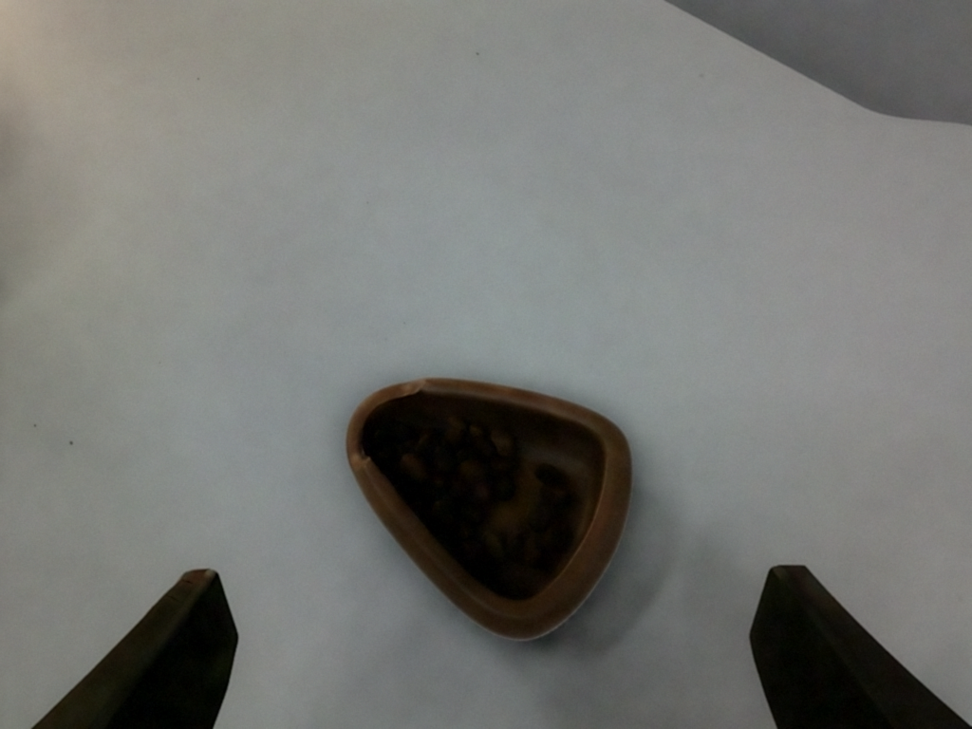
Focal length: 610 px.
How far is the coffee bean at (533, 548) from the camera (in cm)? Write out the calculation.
True span ≈ 2.0 cm
Endpoints: (506, 555), (564, 541)
Span in pixels = √((564 - 506)² + (555 - 541)²) = 60 px
Distance from the camera = focal length · true span / span in pixels = 610 · 2.0 / 60 = 20.3 cm
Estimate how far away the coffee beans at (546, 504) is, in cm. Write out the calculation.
True span ≈ 1.7 cm
Endpoints: (528, 525), (563, 487)
Span in pixels = √((563 - 528)² + (525 - 487)²) = 52 px
Distance from the camera = focal length · true span / span in pixels = 610 · 1.7 / 52 = 19.9 cm
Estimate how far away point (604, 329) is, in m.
0.24
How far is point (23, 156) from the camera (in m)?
0.29
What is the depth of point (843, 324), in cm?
24.6
